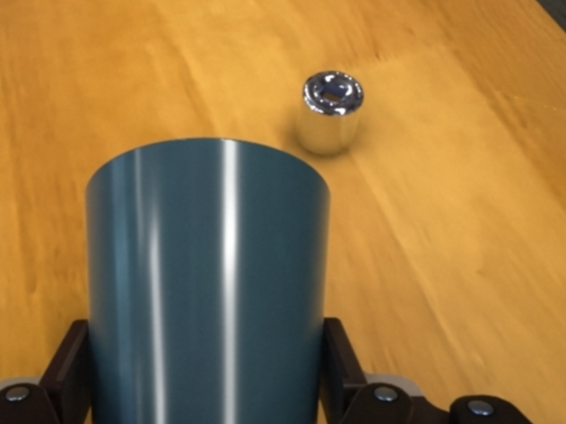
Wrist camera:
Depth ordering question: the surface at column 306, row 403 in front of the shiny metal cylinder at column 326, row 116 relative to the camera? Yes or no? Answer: Yes
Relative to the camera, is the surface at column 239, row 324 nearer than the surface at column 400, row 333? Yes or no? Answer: Yes
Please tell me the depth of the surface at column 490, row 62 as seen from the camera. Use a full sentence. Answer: The image puts the surface at column 490, row 62 at a depth of 12.5 inches.
